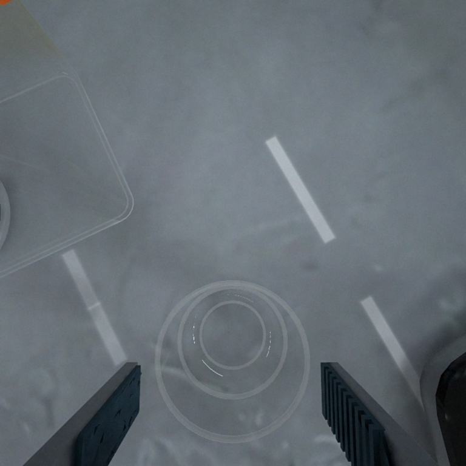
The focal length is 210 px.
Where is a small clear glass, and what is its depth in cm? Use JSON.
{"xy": [261, 378], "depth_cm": 14.1}
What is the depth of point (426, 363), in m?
0.146
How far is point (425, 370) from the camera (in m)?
0.142
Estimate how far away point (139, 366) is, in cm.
10.5
